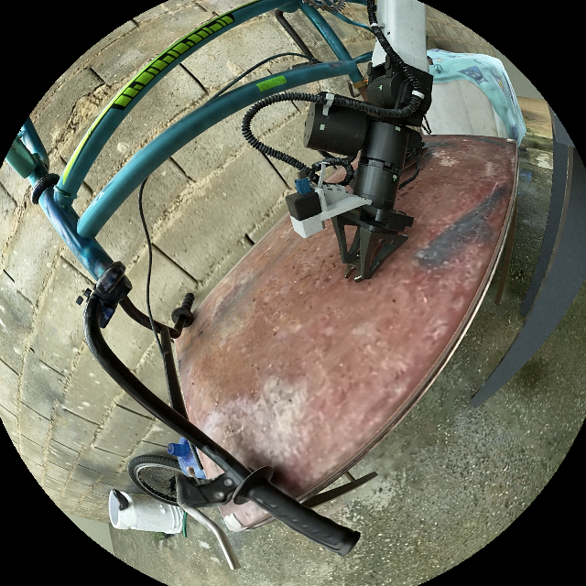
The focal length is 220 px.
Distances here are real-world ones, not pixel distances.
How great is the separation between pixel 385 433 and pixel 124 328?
0.727 meters

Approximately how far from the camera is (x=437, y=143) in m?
0.403

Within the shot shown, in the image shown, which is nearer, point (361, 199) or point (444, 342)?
point (444, 342)

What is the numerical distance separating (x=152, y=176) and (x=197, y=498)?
66.1 cm

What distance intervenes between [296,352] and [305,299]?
0.287 feet

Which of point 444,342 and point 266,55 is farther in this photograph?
point 266,55

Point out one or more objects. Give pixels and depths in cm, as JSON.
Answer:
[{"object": "bike wheel", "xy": [147, 460], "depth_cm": 68.7}]

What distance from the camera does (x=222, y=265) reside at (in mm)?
651

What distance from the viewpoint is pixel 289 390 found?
0.256 meters

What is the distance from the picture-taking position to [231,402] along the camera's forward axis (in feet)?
0.966

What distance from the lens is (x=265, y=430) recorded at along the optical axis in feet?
0.774

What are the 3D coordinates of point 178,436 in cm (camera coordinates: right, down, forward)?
(-55.8, 69.5, 80.2)

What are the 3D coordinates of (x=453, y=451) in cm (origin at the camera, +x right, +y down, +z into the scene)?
(58.8, 58.1, 49.5)

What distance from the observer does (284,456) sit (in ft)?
0.660

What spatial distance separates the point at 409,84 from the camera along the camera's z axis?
126mm

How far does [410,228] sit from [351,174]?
0.135 m

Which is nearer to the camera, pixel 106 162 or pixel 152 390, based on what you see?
pixel 106 162

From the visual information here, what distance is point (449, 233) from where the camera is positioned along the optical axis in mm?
250
